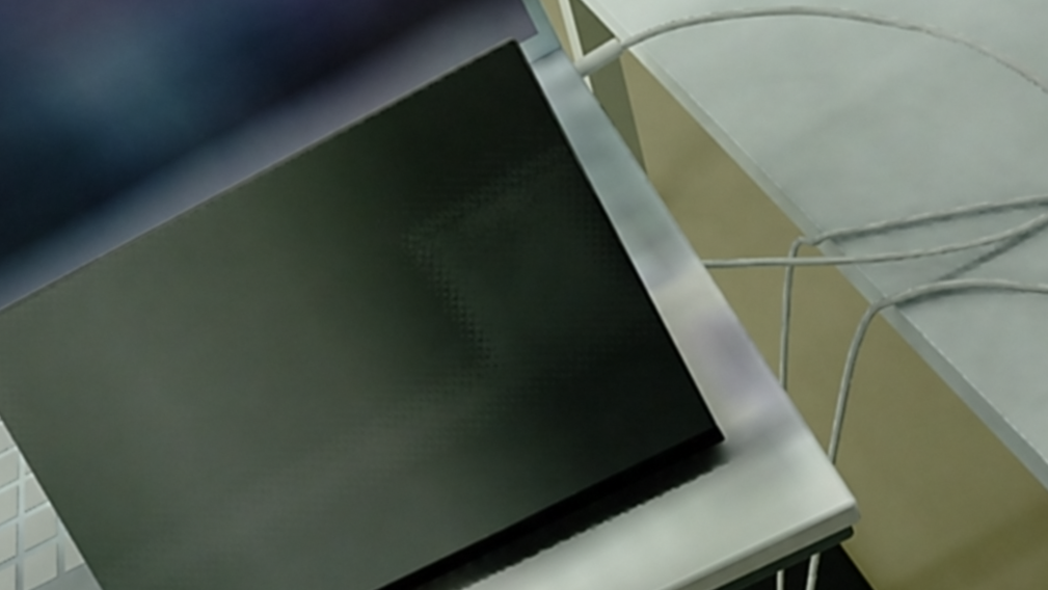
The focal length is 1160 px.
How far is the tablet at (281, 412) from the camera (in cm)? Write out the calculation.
Actual span ≈ 19.3 cm
Opposite edges: (64, 526), (620, 237)
Apparent span = √((620 - 64)² + (526 - 237)²) = 627 px
Distance from the camera = focal length · actual span / apparent span = 1160 · 19.3 / 627 = 35.7 cm
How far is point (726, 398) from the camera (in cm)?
36.5
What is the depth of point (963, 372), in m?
0.444
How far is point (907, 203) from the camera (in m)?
0.507
